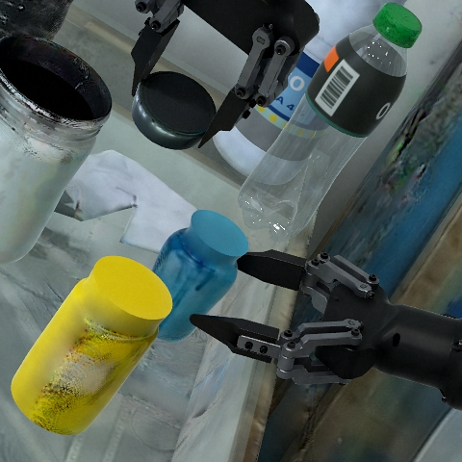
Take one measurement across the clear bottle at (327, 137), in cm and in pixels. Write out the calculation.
True size ≈ 5.5 cm
Opposite edges: (292, 114), (353, 154)
Apparent size = sqrt((353 - 292)^2 + (154 - 114)^2) = 73 px
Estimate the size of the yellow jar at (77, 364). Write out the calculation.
True size ≈ 11.9 cm
Opposite edges: (35, 424), (147, 268)
Apparent size = sqrt((147 - 35)^2 + (424 - 268)^2) = 192 px
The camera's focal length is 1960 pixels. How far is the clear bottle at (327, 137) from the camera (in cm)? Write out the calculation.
Distance from the camera = focal length * true size / apparent size = 1960 * 5.5 / 73 = 147.7 cm
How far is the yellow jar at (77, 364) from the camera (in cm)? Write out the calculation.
Distance from the camera = focal length * true size / apparent size = 1960 * 11.9 / 192 = 121.5 cm
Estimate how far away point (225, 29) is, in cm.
108.8
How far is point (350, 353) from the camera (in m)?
1.284
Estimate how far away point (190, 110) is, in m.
1.151
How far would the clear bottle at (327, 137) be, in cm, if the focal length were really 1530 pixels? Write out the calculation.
Distance from the camera = focal length * true size / apparent size = 1530 * 5.5 / 73 = 115.3 cm
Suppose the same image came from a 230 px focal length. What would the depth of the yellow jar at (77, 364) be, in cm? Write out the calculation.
Distance from the camera = focal length * true size / apparent size = 230 * 11.9 / 192 = 14.3 cm
